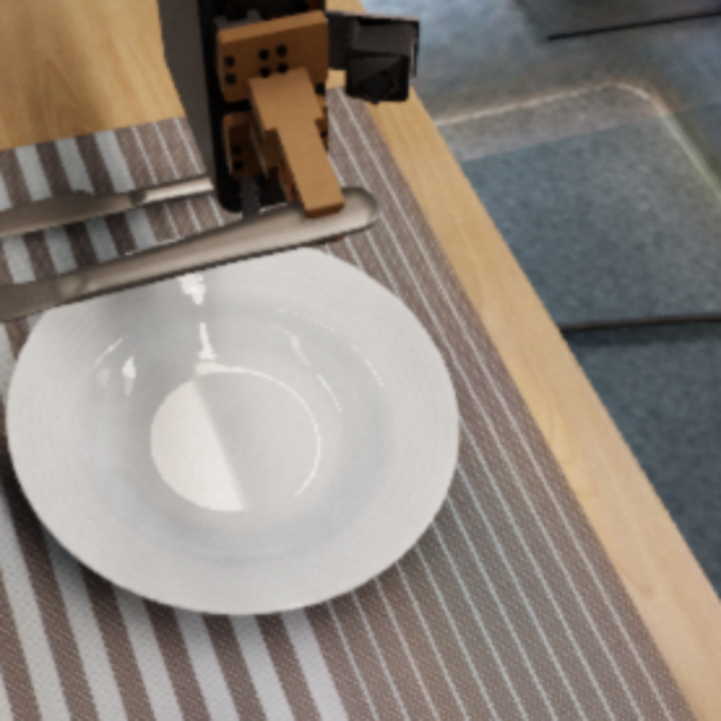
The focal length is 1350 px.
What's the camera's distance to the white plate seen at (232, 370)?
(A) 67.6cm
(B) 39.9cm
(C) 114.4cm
A
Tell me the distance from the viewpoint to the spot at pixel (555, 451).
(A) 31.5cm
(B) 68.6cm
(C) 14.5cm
B
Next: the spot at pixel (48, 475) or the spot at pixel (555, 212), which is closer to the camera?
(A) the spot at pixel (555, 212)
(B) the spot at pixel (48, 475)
B
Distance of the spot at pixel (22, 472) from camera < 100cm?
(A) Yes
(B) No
A
